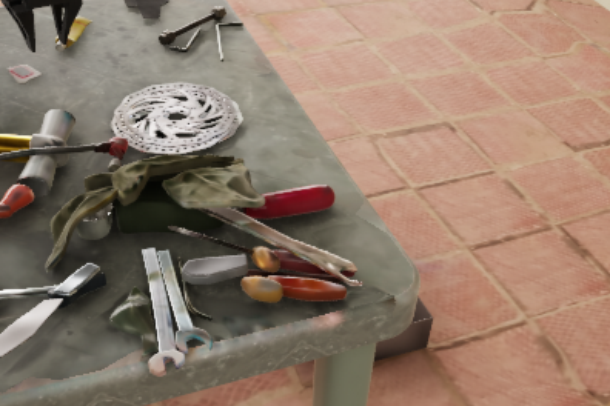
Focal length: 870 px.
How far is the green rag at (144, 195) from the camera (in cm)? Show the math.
Actual size ~ 8.1 cm
Opposite edges: (136, 161), (154, 232)
Size in pixels = sqrt((154 - 136)**2 + (232 - 161)**2) = 73 px
Depth = focal length * actual size / size in pixels = 870 * 8.1 / 73 = 96.5 cm
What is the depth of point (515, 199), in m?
2.334
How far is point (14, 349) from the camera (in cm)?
81.0
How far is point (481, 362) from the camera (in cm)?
184.8
